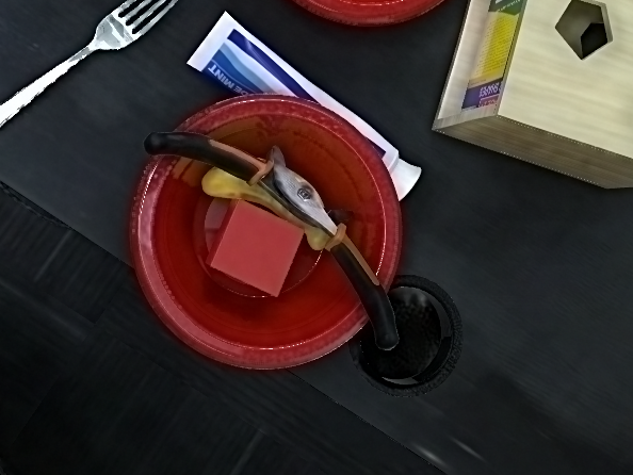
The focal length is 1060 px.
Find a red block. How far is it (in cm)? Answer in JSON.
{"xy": [270, 248], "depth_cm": 68.3}
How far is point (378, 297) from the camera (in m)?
0.671
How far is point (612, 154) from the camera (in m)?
0.657
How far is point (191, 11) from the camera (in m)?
0.737
